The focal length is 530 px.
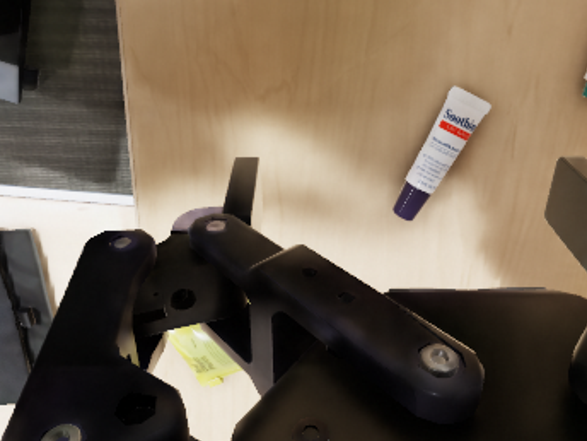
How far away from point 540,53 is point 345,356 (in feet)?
0.932

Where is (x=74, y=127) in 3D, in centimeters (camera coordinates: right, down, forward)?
(-46.9, -20.0, 113.0)

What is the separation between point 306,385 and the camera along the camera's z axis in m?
0.080

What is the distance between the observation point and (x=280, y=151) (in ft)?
1.101

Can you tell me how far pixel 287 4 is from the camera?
0.299 metres

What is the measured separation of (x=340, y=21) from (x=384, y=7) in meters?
0.026

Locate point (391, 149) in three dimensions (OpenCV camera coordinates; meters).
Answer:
(0.061, -0.045, 0.331)

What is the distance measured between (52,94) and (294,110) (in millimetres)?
949

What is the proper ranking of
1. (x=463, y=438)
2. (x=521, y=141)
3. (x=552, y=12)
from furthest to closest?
1. (x=521, y=141)
2. (x=552, y=12)
3. (x=463, y=438)

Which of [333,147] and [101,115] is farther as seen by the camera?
[101,115]

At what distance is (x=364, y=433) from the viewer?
0.073 meters

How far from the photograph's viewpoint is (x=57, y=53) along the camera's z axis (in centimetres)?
106.7

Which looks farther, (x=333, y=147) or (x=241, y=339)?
(x=333, y=147)

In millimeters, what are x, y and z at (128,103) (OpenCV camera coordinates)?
(-102, -73, 328)

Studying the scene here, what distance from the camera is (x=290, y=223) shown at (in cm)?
35.6

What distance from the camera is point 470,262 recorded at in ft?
1.186

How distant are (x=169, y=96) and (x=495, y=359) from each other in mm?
281

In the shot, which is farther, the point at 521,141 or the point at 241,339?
the point at 521,141

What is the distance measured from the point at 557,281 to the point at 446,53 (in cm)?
17.4

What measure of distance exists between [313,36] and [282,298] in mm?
246

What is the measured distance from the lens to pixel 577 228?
0.471ft

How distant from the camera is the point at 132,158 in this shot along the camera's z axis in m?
0.343

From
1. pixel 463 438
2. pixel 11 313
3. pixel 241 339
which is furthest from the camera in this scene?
pixel 11 313
